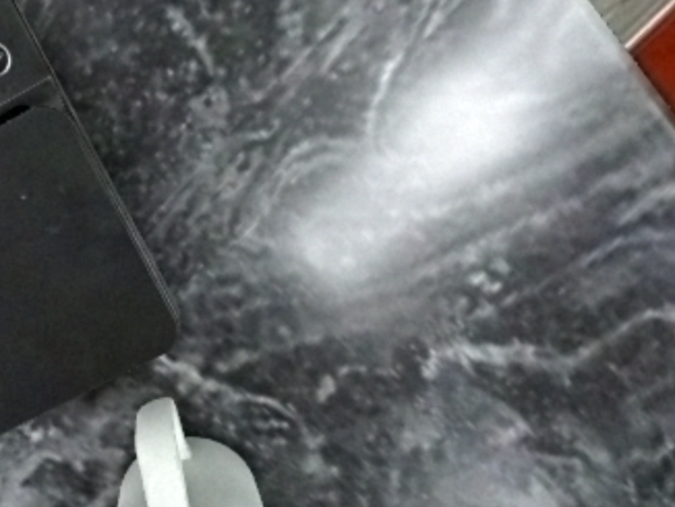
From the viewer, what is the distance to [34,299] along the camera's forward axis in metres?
0.208

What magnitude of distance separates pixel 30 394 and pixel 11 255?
0.227 ft

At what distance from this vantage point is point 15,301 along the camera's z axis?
0.205m

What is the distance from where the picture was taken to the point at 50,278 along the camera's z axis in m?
0.209

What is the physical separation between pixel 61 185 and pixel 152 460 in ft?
0.414

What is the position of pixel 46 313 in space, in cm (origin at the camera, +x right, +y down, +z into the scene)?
(-13.6, 2.7, 21.0)

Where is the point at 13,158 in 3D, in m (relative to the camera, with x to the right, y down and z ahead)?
(-0.142, -0.043, 0.198)

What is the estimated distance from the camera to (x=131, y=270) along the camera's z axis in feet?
0.727

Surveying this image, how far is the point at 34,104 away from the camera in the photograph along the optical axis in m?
0.207

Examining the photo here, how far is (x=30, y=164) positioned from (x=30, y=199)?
1.5cm

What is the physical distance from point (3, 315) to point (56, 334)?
27 millimetres

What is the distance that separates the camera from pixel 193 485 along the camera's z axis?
0.730 feet

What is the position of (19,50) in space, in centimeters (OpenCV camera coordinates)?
(-14.2, -9.2, 20.6)

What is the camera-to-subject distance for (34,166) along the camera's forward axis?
20.1 cm

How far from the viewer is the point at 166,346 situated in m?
0.232

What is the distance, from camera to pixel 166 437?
0.646ft
